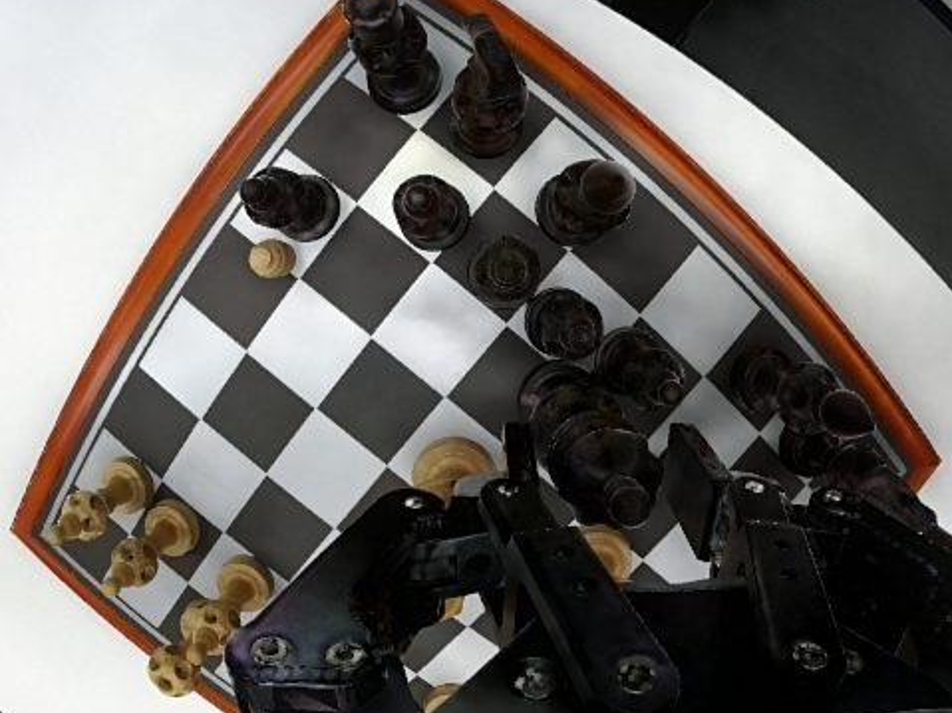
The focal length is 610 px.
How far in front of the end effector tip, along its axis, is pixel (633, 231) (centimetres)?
9.0 cm.

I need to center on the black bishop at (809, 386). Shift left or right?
Right.

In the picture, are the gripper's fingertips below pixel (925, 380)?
Yes.

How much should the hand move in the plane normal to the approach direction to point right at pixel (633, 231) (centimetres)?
Right 2.8 cm / up 5.8 cm.

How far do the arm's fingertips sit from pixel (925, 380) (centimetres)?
23.0 cm.

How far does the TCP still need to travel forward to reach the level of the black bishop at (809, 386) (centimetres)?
2.7 cm.

